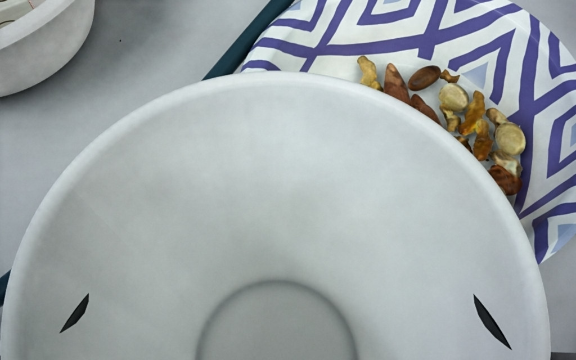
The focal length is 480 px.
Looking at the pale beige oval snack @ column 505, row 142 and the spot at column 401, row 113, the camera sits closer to the spot at column 401, row 113.
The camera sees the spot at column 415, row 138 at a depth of 0.097 m.
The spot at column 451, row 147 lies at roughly 0.092 m from the camera.
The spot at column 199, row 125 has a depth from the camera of 0.103 m.
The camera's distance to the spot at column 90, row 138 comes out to 0.227 m.
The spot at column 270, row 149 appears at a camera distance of 0.117 m.
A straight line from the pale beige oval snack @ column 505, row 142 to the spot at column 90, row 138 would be 0.191 m long.
